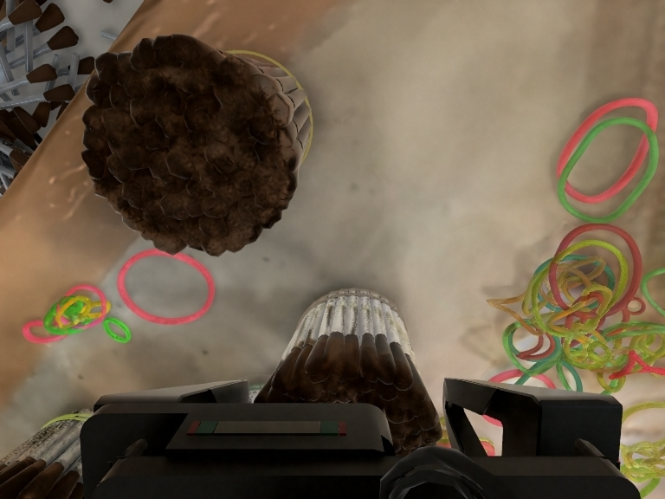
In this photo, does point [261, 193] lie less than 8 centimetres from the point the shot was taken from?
No.
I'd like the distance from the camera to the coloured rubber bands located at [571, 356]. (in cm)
About 20.6 centimetres.
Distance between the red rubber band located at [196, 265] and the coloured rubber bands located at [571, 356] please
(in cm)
Best guess: 17.5 centimetres.
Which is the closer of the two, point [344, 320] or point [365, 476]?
Should be point [365, 476].
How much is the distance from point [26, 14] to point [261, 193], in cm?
About 27.5 centimetres apart.
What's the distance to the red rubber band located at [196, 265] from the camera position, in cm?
19.9 centimetres.
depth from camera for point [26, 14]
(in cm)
Somewhere near 28.9 centimetres.
